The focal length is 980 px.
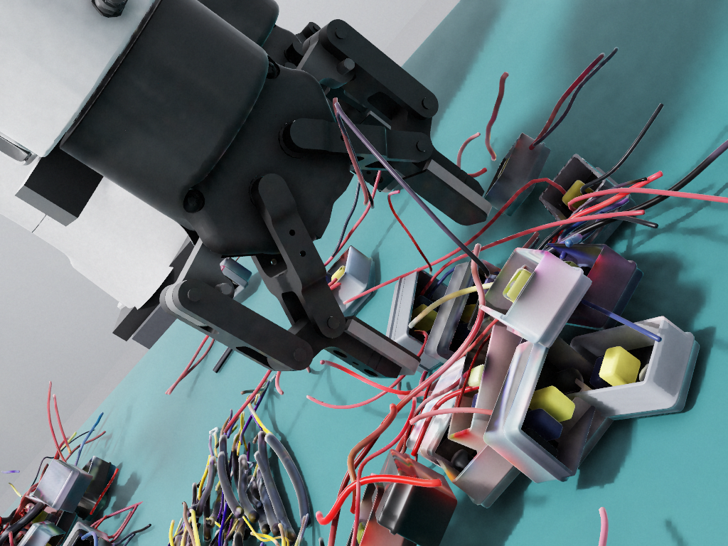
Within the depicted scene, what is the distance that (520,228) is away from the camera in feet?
1.578

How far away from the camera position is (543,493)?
1.154 ft

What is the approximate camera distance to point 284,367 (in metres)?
0.382

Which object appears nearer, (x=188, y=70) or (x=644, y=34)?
(x=188, y=70)

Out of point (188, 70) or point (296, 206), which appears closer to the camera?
point (188, 70)

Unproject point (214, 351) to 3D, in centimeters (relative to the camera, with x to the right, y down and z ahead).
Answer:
(-12.2, 6.4, 80.2)

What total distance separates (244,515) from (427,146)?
0.243 metres

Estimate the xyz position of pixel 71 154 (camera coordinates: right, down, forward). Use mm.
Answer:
(-108, -44, 364)

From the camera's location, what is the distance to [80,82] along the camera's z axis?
327 millimetres

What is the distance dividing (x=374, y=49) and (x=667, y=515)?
21.8 centimetres

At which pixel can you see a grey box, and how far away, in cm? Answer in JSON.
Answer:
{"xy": [64, 478], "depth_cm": 73.4}

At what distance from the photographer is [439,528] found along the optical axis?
1.130 feet

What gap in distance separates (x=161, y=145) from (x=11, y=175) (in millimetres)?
739

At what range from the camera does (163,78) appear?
339 millimetres

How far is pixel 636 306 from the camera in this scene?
36.9 centimetres

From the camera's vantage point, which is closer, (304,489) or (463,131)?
(304,489)

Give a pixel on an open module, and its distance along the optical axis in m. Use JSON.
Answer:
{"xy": [579, 185], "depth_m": 0.415}

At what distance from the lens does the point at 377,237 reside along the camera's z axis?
639 mm

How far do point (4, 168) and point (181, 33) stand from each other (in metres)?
0.742
